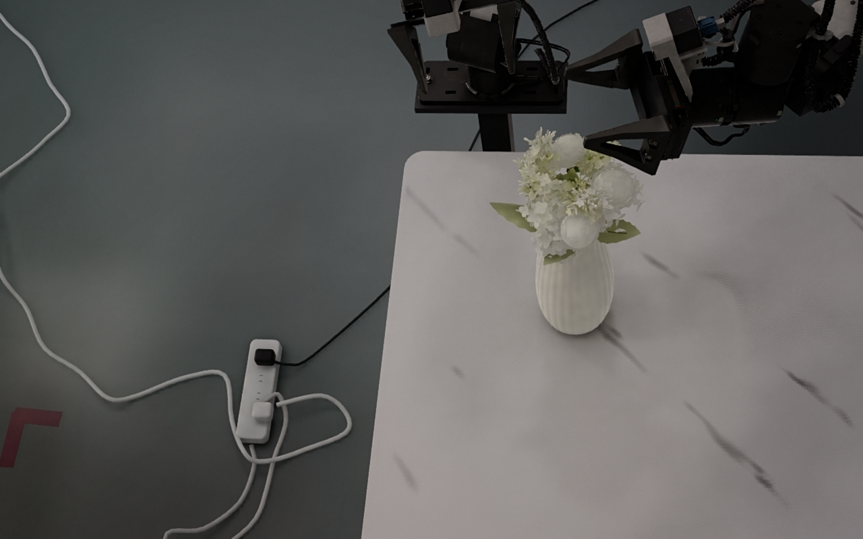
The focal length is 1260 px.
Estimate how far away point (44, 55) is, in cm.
282.7
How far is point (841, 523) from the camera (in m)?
1.42
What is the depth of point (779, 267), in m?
1.58
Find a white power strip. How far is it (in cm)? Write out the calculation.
Location: (250, 427)
Endpoints: (251, 443), (268, 339)
Apparent span = sqrt((268 - 251)^2 + (443 - 339)^2) = 105 px
True span ≈ 20.5 cm
Depth = focal length * true span / apparent span = 1260 * 20.5 / 105 = 246.0 cm
